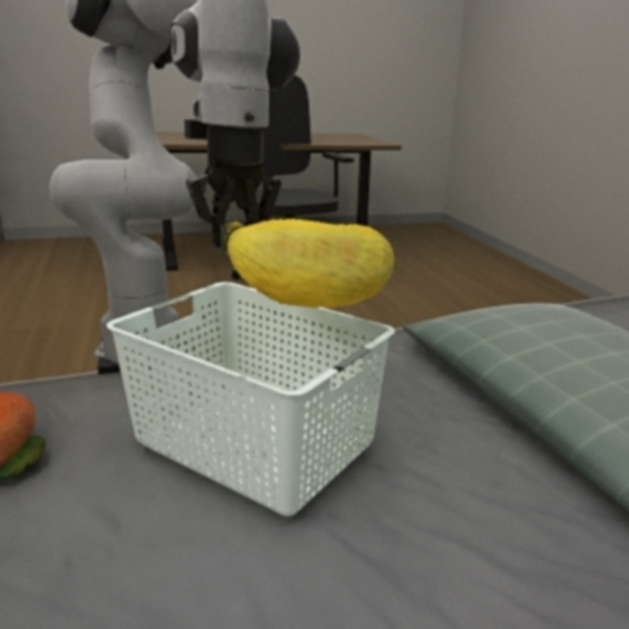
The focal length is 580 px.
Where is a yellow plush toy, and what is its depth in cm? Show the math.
Location: (265, 260)
Opposite edges: (229, 256), (393, 272)
Span in pixels = sqrt((393 - 229)^2 + (272 - 256)^2) = 165 px
True span ≈ 22.2 cm
Distance from the camera = focal length * true span / span in pixels = 580 * 22.2 / 165 = 78.0 cm
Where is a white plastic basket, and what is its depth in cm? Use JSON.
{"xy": [285, 435], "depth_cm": 70.4}
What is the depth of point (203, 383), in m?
0.756
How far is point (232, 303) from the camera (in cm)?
102.5
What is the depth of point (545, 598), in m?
0.677
